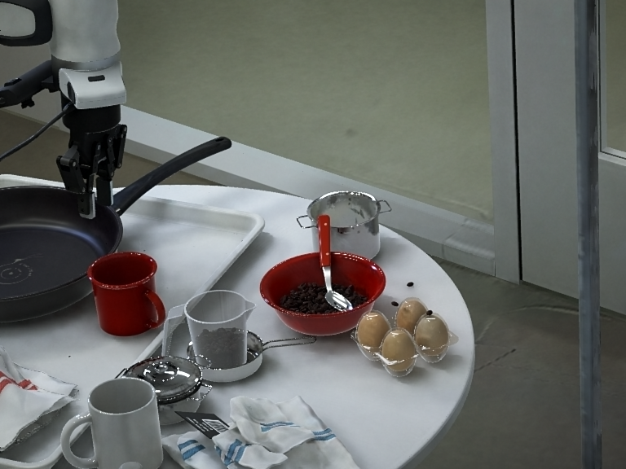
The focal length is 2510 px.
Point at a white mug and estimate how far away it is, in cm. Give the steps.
Position in the image: (113, 422)
Opposite edges: (66, 422), (159, 422)
Size in the image = 159 − 66 = 93 px
Actual size ≈ 11.0 cm
Distance from the camera = focal length × actual size ÷ size in the image = 2510 × 11.0 ÷ 93 = 296.9 cm
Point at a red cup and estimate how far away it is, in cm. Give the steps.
Position in the image: (118, 298)
Opposite edges: (118, 252), (135, 335)
Size in the image = √((135 − 118)² + (335 − 252)²) = 85 px
Actual size ≈ 11.5 cm
Distance from the camera = focal length × actual size ÷ size in the image = 2510 × 11.5 ÷ 85 = 339.6 cm
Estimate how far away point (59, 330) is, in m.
3.297
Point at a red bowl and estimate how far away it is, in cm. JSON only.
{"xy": [271, 286], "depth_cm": 328.9}
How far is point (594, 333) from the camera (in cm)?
285.4
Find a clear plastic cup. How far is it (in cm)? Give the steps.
Position in the image: (209, 340)
Opposite edges: (166, 318), (246, 334)
Size in the image = √((246 − 166)² + (334 − 318)²) = 82 px
Actual size ≈ 10.4 cm
Distance from the camera = focal length × actual size ÷ size in the image = 2510 × 10.4 ÷ 82 = 318.3 cm
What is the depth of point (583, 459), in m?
2.927
